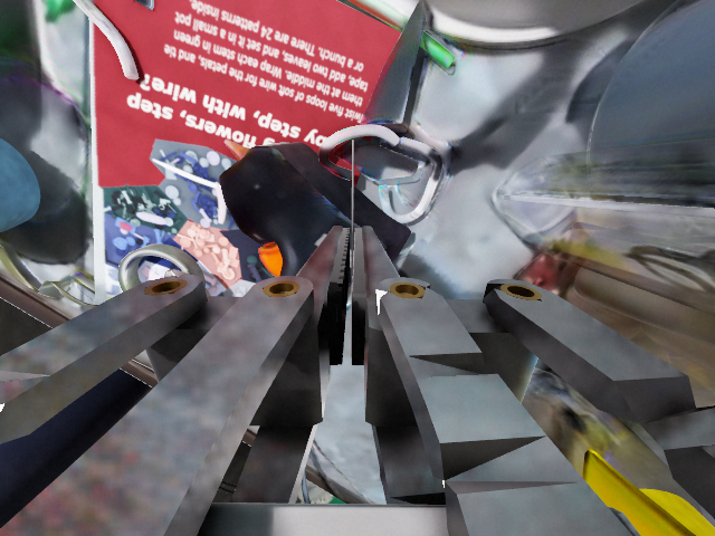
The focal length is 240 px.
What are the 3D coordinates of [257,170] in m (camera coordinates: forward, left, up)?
(0.134, 0.055, 0.054)

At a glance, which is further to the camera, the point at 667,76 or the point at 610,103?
the point at 610,103

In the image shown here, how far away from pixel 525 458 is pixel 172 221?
206 millimetres

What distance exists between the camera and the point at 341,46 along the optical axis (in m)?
0.134

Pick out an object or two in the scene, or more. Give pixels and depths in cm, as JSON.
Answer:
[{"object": "green pipe cleaner", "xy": [392, 16], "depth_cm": 13.1}, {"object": "whitish curved rod", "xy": [84, 3], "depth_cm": 12.1}]

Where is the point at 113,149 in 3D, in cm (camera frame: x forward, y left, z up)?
(14.9, 14.9, 7.3)

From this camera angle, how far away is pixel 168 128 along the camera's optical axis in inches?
5.74

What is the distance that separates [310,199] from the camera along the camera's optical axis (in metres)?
0.137

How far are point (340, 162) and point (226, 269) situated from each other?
0.111 metres

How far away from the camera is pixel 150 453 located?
0.057 ft

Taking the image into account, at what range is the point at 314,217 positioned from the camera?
0.139 meters

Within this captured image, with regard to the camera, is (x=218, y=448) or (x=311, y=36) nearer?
(x=218, y=448)

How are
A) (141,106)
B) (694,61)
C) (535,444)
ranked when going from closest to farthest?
1. (535,444)
2. (694,61)
3. (141,106)

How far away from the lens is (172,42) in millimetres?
132

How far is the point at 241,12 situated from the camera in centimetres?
12.9

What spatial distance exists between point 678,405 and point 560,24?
20.4 cm

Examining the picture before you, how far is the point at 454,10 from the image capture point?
0.131 m

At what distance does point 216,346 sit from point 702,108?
7.86 inches
